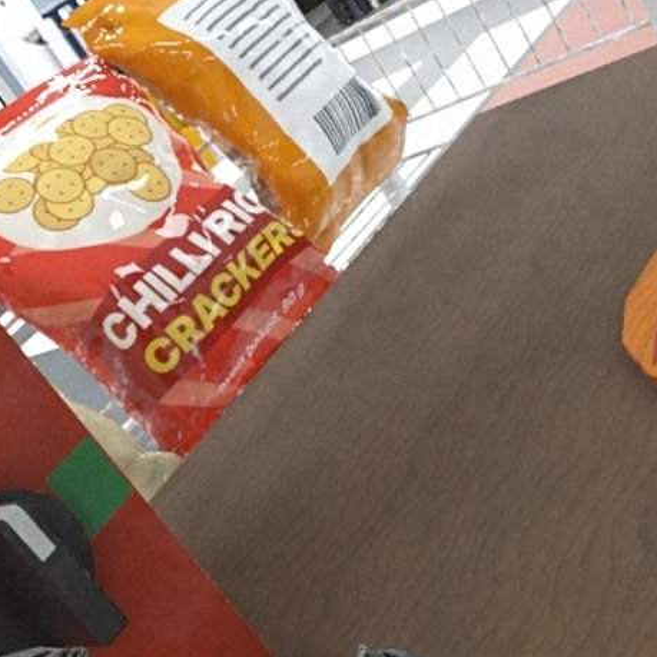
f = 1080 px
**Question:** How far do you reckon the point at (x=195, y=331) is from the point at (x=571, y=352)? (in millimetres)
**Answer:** 227 mm

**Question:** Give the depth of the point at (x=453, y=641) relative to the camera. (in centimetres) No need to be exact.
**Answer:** 29 cm

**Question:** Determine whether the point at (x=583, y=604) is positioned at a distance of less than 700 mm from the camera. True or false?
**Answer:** true

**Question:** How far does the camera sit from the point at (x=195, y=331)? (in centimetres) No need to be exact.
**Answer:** 55 cm

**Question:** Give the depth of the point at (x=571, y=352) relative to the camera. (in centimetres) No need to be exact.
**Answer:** 39 cm

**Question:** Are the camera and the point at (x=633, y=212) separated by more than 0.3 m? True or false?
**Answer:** true

